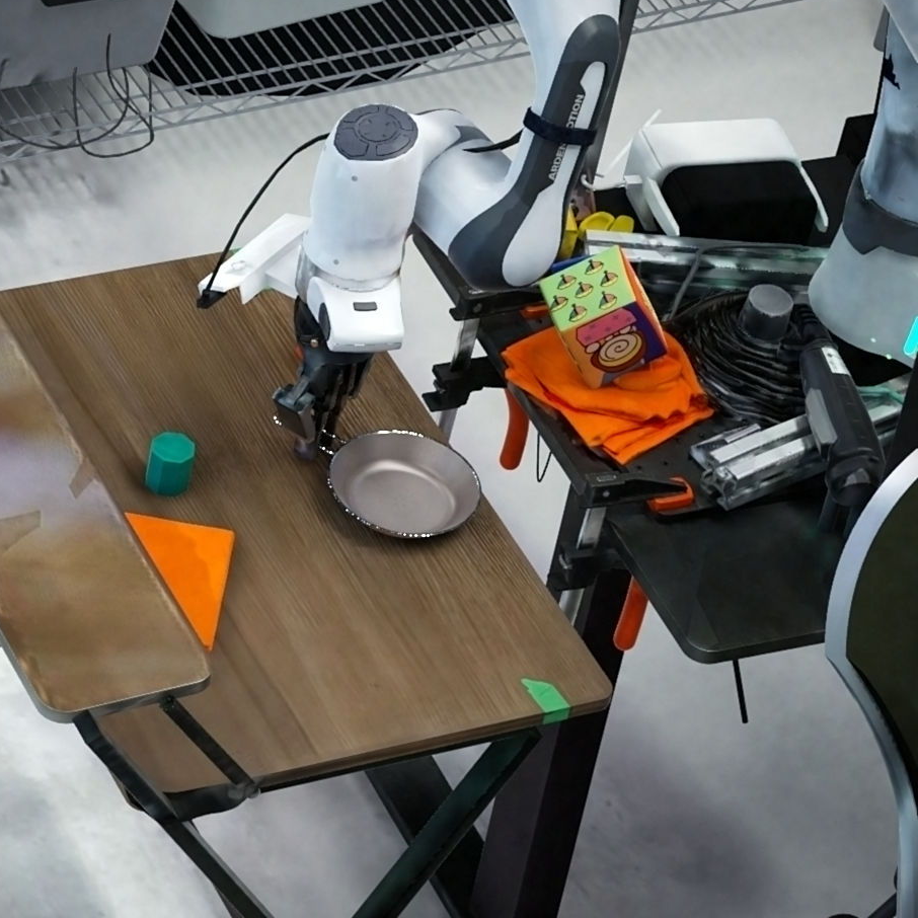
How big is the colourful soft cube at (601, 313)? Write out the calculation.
True size ~ 11.7 cm
Opposite edges: (574, 258), (630, 370)
Apparent size = sqrt((630 - 574)**2 + (370 - 258)**2) = 125 px
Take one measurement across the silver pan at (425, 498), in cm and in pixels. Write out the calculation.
True size ~ 13.5 cm
Opposite edges: (329, 482), (481, 485)
Apparent size = sqrt((481 - 329)**2 + (485 - 482)**2) = 152 px
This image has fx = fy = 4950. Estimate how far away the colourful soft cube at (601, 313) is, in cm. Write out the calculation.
Distance = focal length * true size / apparent size = 4950 * 11.7 / 125 = 463.3 cm
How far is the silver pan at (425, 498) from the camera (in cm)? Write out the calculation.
Distance = focal length * true size / apparent size = 4950 * 13.5 / 152 = 439.6 cm
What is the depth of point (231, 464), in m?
4.344
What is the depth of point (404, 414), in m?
4.429
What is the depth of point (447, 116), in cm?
421.0
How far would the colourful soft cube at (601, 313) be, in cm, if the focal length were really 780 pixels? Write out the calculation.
Distance = focal length * true size / apparent size = 780 * 11.7 / 125 = 73.0 cm
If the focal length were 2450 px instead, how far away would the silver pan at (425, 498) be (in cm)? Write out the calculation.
Distance = focal length * true size / apparent size = 2450 * 13.5 / 152 = 217.6 cm
